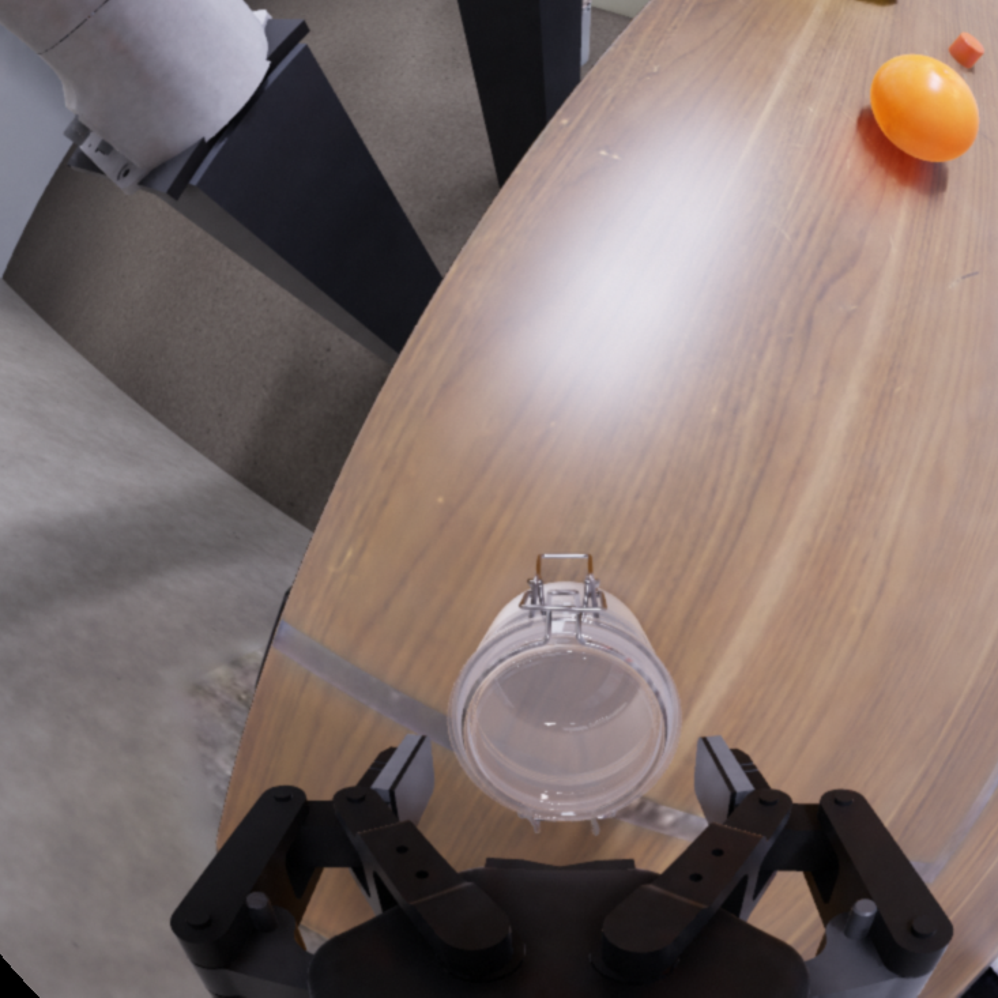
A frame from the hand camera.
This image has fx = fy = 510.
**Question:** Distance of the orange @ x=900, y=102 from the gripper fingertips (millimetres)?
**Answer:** approx. 377 millimetres

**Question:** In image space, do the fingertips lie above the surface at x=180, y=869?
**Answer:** yes

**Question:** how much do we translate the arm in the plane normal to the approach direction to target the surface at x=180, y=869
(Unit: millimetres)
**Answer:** left: 274 millimetres and down: 184 millimetres

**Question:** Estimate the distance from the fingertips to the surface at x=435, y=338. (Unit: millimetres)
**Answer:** approx. 198 millimetres

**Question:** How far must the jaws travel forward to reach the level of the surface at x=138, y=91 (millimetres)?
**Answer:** approx. 13 millimetres

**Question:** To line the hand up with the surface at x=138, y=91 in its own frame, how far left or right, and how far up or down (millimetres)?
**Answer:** left: 273 millimetres and up: 337 millimetres

